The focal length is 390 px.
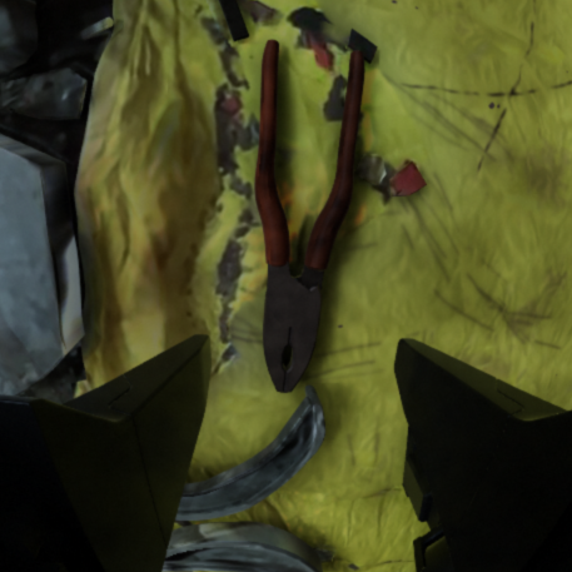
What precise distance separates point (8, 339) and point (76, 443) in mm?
168

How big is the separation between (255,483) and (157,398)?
18.7cm

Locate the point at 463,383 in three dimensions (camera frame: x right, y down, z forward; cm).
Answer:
(3.6, 1.9, 7.2)

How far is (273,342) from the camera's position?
0.214 m

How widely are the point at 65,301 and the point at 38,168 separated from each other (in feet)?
0.208

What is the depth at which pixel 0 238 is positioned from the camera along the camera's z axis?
14.8cm

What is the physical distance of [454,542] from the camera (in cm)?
6.6

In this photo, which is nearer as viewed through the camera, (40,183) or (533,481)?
(533,481)

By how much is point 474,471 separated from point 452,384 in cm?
1.9

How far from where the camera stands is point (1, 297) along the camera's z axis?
156mm

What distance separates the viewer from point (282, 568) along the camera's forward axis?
24.3 cm

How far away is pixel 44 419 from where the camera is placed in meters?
0.034

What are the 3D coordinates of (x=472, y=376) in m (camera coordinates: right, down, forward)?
(0.040, 0.018, 0.076)

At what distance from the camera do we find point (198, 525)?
0.252 metres

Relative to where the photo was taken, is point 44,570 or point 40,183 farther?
point 40,183

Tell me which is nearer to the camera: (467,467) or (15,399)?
(15,399)

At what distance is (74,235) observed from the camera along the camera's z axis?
174mm
